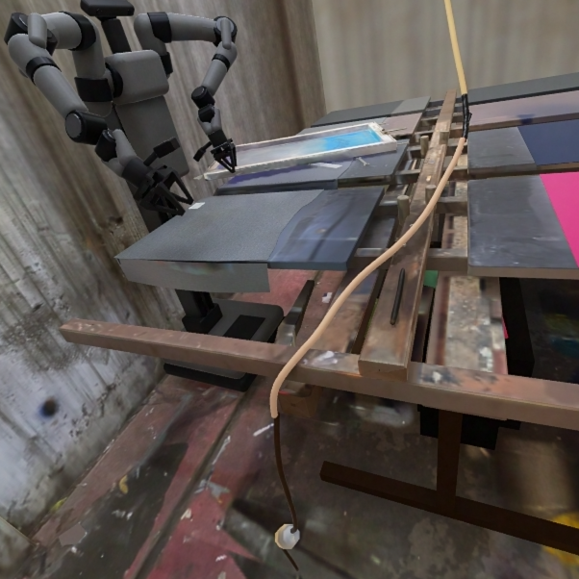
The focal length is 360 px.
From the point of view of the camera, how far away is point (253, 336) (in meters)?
1.666

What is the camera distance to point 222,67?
1242 millimetres

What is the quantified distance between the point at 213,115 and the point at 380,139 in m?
0.601

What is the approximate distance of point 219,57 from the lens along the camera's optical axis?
1238 mm

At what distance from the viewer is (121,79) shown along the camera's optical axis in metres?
1.092

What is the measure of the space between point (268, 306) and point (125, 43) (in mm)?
1196

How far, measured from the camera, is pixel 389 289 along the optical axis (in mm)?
532

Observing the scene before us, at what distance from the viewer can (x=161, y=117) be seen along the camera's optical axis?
49.29 inches

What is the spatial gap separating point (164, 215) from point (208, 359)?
105.5 centimetres

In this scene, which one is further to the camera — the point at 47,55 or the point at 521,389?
the point at 47,55

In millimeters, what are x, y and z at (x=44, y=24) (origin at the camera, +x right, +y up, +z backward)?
(-542, 587, -790)

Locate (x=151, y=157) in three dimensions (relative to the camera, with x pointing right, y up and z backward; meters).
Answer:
(-0.290, 0.277, -0.750)

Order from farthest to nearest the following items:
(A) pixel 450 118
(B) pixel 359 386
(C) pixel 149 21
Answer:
(A) pixel 450 118
(C) pixel 149 21
(B) pixel 359 386

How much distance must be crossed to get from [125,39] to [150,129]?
262 millimetres

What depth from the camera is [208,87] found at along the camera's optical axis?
121.7 centimetres

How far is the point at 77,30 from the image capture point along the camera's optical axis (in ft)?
3.093

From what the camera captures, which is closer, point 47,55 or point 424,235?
point 424,235
